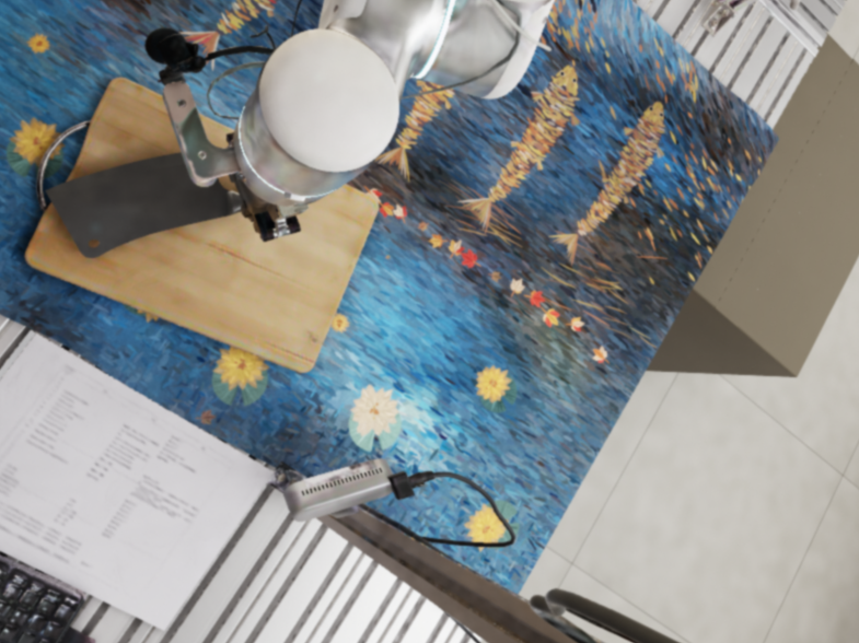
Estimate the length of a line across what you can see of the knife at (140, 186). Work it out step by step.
True span ≈ 8.1 cm
Endpoints: (132, 161), (155, 232)
Span in the image = √((155 - 132)² + (232 - 161)²) = 75 px
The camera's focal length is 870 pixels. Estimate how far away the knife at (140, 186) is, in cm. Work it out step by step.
Depth = focal length · true span / span in the image = 870 · 8.1 / 75 = 94.0 cm
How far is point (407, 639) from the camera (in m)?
1.090
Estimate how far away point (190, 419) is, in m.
1.000
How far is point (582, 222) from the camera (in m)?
1.224
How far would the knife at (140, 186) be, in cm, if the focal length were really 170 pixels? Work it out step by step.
Depth = focal length · true span / span in the image = 170 · 8.1 / 75 = 18.4 cm
